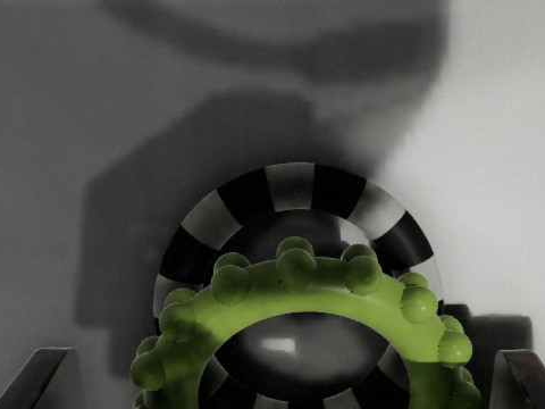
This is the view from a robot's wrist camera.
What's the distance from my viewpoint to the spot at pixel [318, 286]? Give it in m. 0.102
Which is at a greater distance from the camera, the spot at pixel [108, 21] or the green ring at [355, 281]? spot at pixel [108, 21]
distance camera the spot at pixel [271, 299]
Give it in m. 0.103
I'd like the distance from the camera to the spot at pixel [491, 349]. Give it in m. 0.129
